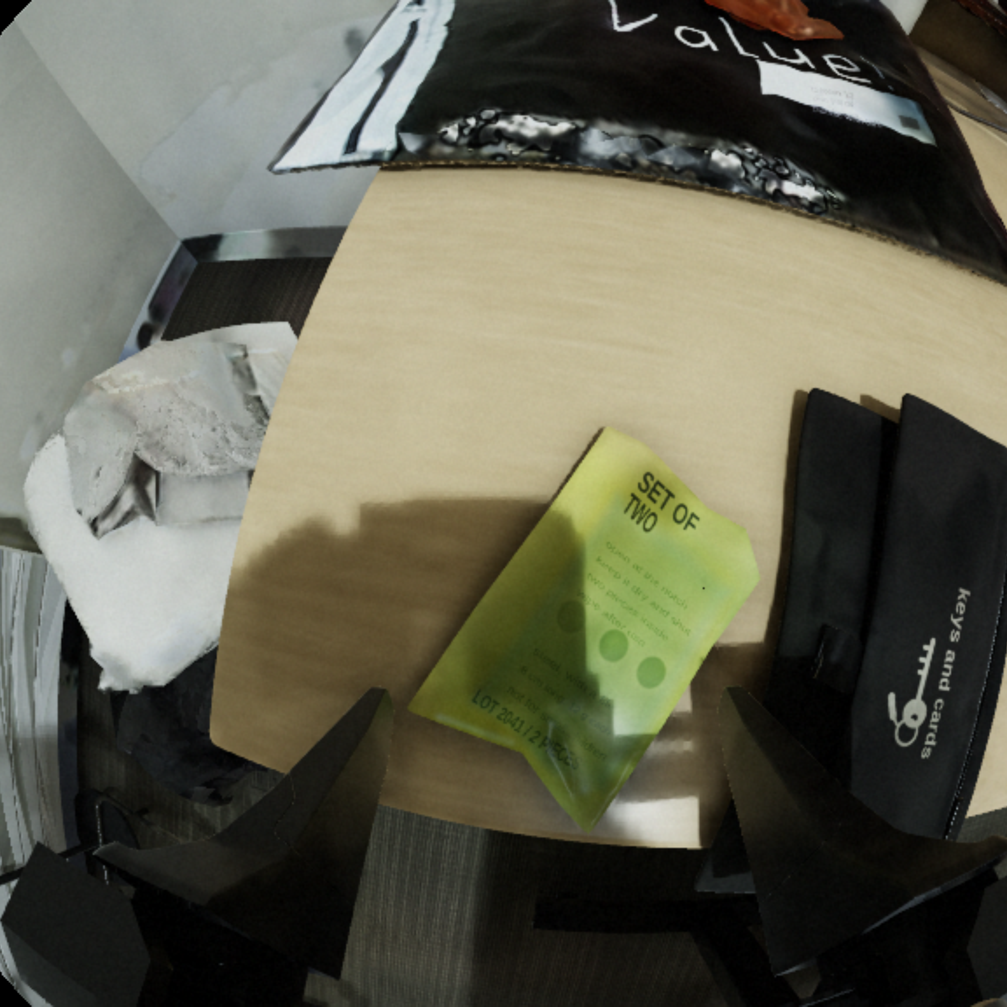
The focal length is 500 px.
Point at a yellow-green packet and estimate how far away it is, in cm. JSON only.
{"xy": [625, 579], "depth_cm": 13.0}
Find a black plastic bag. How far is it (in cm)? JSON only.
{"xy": [499, 83], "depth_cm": 16.3}
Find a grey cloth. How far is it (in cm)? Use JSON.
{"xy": [147, 420], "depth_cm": 49.6}
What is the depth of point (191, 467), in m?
0.520
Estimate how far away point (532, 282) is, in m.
0.160
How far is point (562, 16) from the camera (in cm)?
17.7
